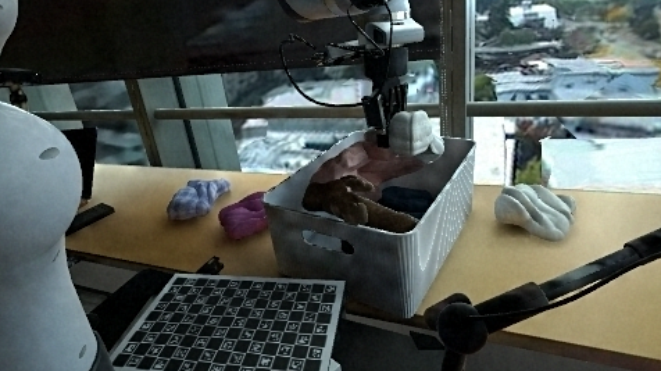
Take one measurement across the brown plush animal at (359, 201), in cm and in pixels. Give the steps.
Real size ≈ 17.9 cm
Opposite edges: (307, 186), (416, 218)
Size in the image = √((416 − 307)² + (218 − 186)²) = 114 px
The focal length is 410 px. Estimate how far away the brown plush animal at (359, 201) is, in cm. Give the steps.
Depth = focal length × real size ÷ size in the image = 410 × 17.9 ÷ 114 = 64.4 cm
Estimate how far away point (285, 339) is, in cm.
54.6
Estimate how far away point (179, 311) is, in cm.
62.4
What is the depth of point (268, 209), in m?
0.723
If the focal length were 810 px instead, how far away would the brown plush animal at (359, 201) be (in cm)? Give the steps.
Depth = focal length × real size ÷ size in the image = 810 × 17.9 ÷ 114 = 127.2 cm
